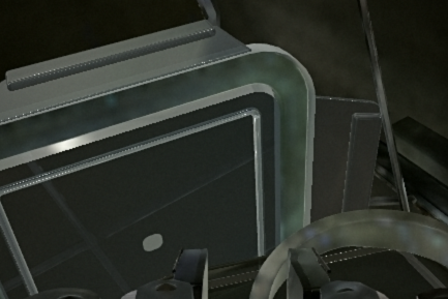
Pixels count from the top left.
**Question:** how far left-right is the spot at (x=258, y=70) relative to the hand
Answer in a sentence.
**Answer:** For the fingers to line up with the spot at (x=258, y=70), the hand should shift 0.005 m right.

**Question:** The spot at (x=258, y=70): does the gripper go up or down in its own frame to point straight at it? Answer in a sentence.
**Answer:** In the gripper's own frame, the vertical direction toward the spot at (x=258, y=70) is up.

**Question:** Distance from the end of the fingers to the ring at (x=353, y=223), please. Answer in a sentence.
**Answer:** The Euclidean distance from the gripper fingertips to the ring at (x=353, y=223) is 0.052 m.

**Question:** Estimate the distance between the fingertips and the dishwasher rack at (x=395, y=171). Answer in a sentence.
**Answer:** The Euclidean distance from the gripper fingertips to the dishwasher rack at (x=395, y=171) is 0.094 m.

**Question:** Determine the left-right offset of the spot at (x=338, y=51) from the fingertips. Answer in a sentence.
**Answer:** In the left-right direction, the spot at (x=338, y=51) is displaced from the claw by 0.064 m right.

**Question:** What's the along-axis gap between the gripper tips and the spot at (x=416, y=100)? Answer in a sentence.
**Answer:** Looking down the gripper's axis, the fingertips are behind the spot at (x=416, y=100) by 0.117 m.

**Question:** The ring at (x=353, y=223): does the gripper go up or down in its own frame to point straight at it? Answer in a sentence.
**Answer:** To aim directly at the ring at (x=353, y=223), the end effector must shift, in its own frame, up.

